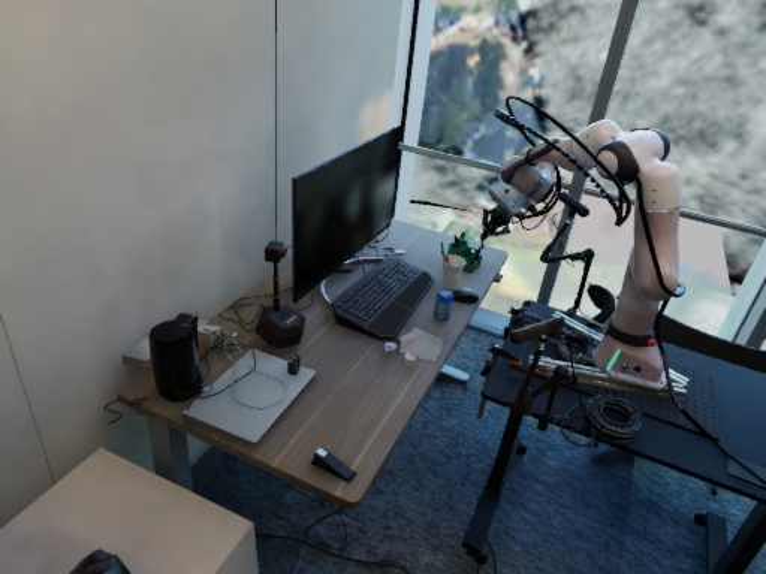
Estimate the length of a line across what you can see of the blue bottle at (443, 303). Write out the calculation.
Real span ≈ 11.0 cm
Edges: (440, 321), (446, 289)
Span in the image = √((446 − 440)² + (321 − 289)²) = 33 px
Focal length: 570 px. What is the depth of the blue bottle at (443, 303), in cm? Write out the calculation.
Distance from the camera = focal length × real span ÷ span in the image = 570 × 11.0 ÷ 33 = 190.0 cm
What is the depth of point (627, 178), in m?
1.477
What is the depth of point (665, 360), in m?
1.686
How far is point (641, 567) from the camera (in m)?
2.075
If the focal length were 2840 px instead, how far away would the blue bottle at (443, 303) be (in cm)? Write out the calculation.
Distance from the camera = focal length × real span ÷ span in the image = 2840 × 11.0 ÷ 33 = 946.7 cm
